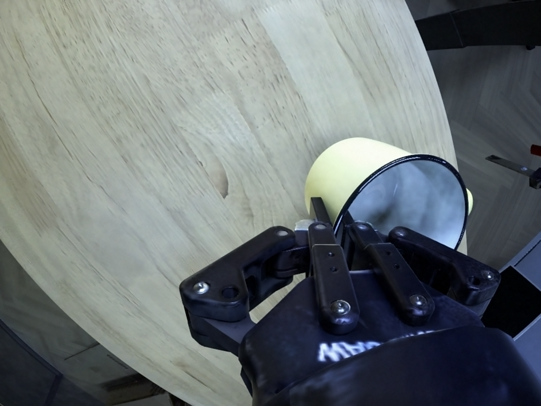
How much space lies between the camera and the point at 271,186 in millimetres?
245

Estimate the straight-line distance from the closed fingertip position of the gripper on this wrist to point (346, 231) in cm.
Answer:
3.9

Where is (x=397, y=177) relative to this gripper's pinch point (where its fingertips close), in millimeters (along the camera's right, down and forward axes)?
(69, -27, 35)

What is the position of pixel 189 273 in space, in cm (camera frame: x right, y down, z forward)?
(-8.3, 7.2, 27.0)

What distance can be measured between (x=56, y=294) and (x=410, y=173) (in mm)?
401

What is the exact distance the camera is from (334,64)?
20.9 cm

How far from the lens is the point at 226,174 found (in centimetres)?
23.5

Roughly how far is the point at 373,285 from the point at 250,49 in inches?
7.52

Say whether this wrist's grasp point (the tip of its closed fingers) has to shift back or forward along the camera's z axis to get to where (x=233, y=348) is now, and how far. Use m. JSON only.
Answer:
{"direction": "back", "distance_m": 0.093}

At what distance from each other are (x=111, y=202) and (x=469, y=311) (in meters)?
0.27

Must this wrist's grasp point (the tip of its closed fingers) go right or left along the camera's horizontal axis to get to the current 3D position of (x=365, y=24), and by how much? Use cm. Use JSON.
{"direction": "right", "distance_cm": 4.8}

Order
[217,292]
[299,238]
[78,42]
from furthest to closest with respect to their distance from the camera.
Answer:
[78,42], [299,238], [217,292]

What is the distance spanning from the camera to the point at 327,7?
7.40 inches

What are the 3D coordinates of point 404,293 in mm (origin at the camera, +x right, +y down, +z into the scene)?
(42, 28, 77)

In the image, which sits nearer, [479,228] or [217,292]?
[217,292]

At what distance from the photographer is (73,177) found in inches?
8.39

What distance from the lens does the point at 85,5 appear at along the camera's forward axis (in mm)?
155

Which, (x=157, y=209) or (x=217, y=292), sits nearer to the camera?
(x=217, y=292)

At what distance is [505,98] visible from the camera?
3.172ft

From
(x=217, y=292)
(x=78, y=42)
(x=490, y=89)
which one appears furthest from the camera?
(x=490, y=89)

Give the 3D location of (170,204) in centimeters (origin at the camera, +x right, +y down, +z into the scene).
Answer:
(-9.0, 0.1, 23.8)

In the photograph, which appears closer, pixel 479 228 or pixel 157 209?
pixel 157 209

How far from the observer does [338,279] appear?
0.09 m

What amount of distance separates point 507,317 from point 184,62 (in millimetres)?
1699

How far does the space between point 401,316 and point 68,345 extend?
186.6 centimetres

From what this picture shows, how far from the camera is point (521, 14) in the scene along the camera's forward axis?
236mm

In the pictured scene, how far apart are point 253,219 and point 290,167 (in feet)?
0.19
